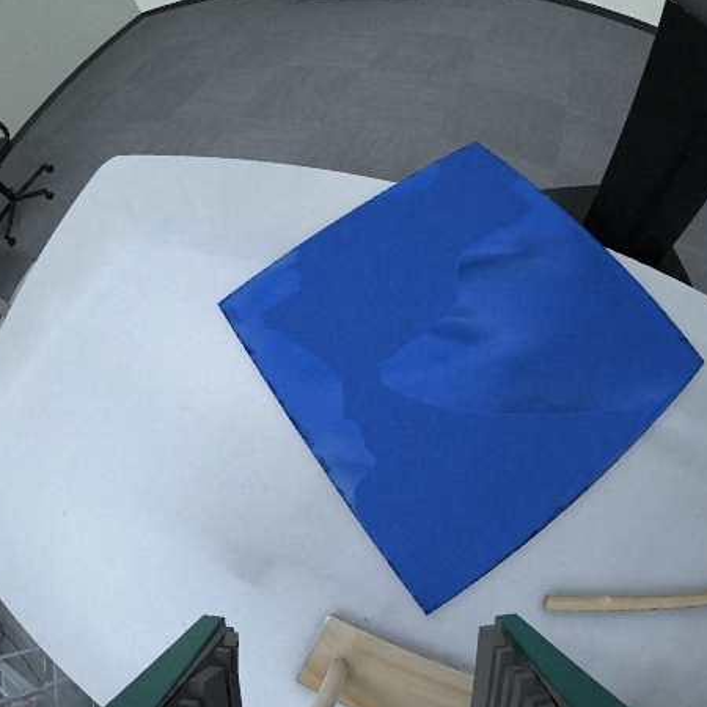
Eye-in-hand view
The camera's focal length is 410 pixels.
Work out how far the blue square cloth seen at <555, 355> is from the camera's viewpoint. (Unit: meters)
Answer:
approximately 0.377 m
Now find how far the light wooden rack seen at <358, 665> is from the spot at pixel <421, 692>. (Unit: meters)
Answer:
approximately 0.063 m
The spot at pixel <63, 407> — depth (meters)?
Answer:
approximately 0.464 m
